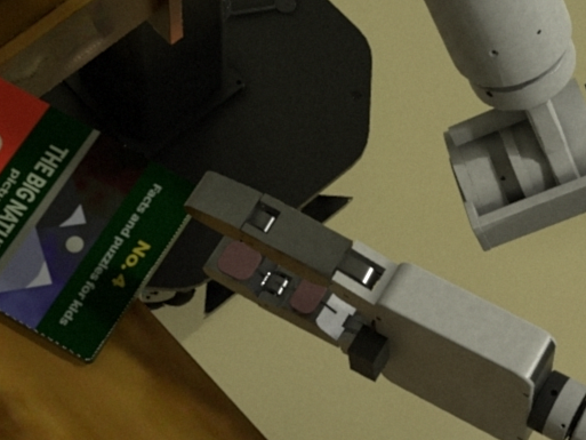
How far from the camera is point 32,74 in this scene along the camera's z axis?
1.53 metres

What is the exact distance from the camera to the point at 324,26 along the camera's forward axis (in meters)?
2.16

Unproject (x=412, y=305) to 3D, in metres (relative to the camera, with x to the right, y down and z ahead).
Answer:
(0.085, 0.061, 1.159)

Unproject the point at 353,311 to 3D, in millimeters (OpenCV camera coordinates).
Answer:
(48, 72, 1299)

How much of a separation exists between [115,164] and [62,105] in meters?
0.73

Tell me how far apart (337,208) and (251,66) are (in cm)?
22.4

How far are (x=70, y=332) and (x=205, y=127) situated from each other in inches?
31.33

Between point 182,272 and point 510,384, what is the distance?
90.6 cm

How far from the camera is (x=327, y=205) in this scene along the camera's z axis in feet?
7.18

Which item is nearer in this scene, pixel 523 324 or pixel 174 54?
pixel 523 324

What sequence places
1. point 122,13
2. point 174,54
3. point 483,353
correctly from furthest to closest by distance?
point 174,54 → point 122,13 → point 483,353

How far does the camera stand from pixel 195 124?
2.09m

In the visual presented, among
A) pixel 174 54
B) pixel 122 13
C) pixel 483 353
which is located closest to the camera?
pixel 483 353

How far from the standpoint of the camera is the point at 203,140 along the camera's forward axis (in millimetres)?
2087

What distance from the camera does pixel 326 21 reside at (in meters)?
2.17

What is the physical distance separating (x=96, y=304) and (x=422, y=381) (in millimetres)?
279

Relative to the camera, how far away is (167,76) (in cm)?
196.4

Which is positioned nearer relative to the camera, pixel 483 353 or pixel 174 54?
pixel 483 353

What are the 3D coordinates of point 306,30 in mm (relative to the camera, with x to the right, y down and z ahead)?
(18, -251, 2159)

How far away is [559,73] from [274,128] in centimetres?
91.3

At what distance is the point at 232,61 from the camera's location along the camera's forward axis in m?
2.14

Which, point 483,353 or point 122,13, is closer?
point 483,353

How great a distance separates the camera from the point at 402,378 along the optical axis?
127.3 cm
